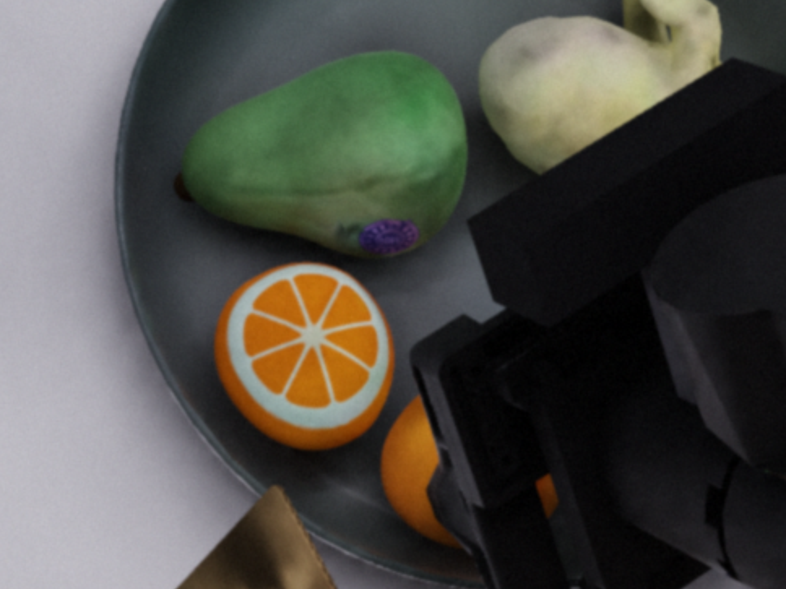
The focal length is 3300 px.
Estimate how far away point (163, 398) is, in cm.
104.2
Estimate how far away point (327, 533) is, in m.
1.002
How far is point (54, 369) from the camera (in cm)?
103.7
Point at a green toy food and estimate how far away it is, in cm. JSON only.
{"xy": [285, 151], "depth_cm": 101.2}
